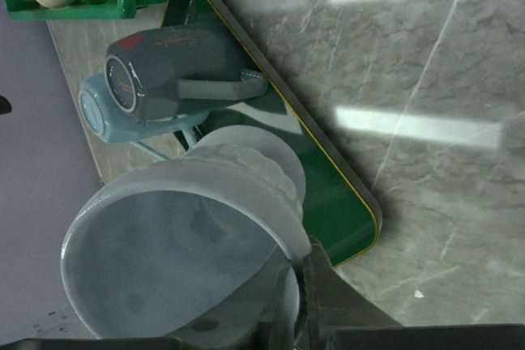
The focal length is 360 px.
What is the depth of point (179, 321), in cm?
15.9
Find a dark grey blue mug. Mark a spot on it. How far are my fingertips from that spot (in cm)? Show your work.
Where the fingertips would meet: pixel (299, 226), depth ≈ 14.0 cm
Dark grey blue mug: pixel (219, 73), depth ≈ 32.1 cm
Ahead = object depth - fingertip depth = 32.1 - 14.0 = 18.1 cm
Right of the fingertips ≈ -7.7 cm
Down from the fingertips ≈ -11.1 cm
Straight-line distance = sqrt(ahead^2 + right^2 + down^2) = sqrt(18.1^2 + (-7.7)^2 + (-11.1)^2) = 22.6 cm
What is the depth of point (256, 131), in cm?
19.1
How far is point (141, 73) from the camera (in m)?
0.279
